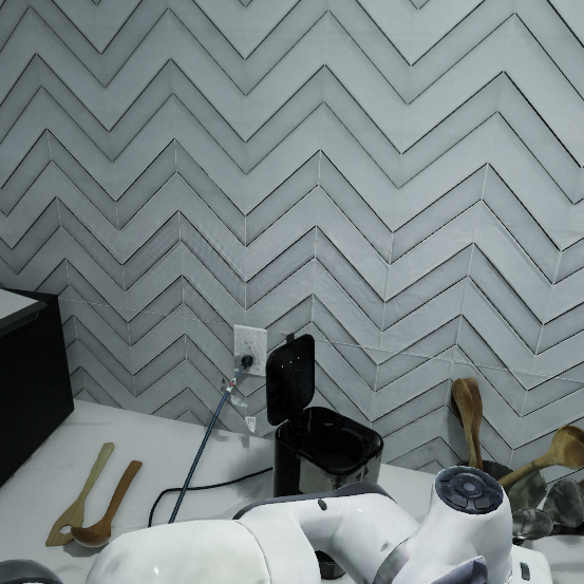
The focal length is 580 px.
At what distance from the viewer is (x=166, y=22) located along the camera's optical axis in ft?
3.49

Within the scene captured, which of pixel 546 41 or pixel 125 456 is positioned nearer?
pixel 546 41

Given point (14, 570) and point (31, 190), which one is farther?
point (31, 190)

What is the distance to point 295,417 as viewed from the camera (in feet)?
3.48

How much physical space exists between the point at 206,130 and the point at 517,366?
0.77 meters

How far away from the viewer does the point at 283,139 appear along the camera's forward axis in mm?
1092

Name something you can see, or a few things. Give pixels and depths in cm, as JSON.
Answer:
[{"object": "metal utensil", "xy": [557, 505], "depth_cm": 90.1}, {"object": "light wooden spatula", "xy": [73, 519], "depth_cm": 113.5}, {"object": "round wooden spoon", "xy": [567, 438], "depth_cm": 101.1}, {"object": "silver ladle", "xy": [531, 524], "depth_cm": 90.1}, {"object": "light wooden utensil", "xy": [466, 396], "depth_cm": 109.7}]

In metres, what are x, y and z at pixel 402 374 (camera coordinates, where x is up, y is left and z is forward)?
(-0.174, -0.234, 1.223)

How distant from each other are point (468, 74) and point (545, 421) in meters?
0.69

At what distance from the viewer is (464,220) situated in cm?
106.4

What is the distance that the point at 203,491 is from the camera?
1226 millimetres

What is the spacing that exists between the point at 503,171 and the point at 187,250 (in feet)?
2.12

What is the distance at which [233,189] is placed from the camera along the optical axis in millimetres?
1158

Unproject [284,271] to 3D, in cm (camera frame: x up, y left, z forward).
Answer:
(4.2, 1.6, 120.1)

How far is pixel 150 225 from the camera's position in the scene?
124.2cm

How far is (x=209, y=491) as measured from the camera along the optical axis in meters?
1.23

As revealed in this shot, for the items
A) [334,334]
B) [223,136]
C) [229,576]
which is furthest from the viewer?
[334,334]

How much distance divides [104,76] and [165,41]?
15.3 cm
